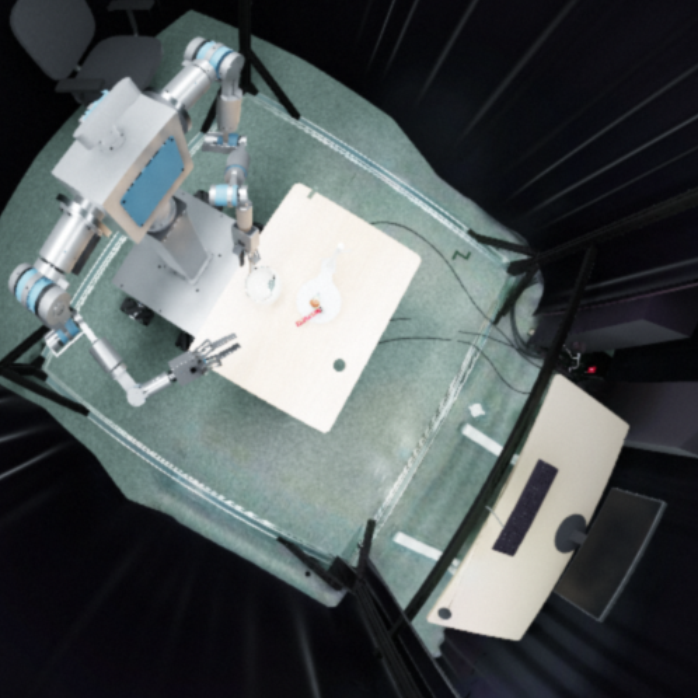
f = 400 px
> How much distance separates the camera from pixel <362, 154> (m)?
2.18 m
> How much distance separates the camera from pixel <283, 544> (m)?
1.99 m
> How much distance separates the camera from pixel <149, 667> (m)?
0.87 m
